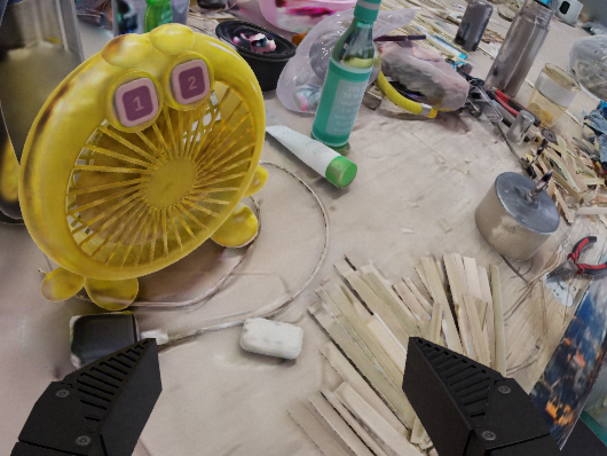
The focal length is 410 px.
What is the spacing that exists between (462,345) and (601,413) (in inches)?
45.00

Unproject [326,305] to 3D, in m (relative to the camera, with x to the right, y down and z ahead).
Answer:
(0.022, 0.071, 0.371)

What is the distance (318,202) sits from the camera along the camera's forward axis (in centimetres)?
44.9

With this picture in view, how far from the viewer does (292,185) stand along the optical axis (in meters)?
0.462

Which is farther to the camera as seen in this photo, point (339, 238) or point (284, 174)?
point (284, 174)

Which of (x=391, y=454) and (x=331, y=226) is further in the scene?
(x=331, y=226)

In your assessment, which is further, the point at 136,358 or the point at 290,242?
the point at 290,242

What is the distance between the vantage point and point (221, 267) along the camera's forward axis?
37.5 centimetres

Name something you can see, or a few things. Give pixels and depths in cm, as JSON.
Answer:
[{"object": "yellow desk fan", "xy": [141, 77], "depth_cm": 20.2}, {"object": "white small block", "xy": [270, 336], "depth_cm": 32.4}]

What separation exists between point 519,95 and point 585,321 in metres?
0.556

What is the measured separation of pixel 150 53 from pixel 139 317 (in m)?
0.221

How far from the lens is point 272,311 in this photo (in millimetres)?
355

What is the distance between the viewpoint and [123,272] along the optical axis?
0.956ft

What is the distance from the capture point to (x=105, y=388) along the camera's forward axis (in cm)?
12.1

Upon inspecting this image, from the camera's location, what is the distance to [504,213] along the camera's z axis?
1.421 ft

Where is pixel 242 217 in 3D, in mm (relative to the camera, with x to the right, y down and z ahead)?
(-58, -10, 385)

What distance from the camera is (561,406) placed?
34.5 centimetres

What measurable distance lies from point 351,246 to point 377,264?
33 mm
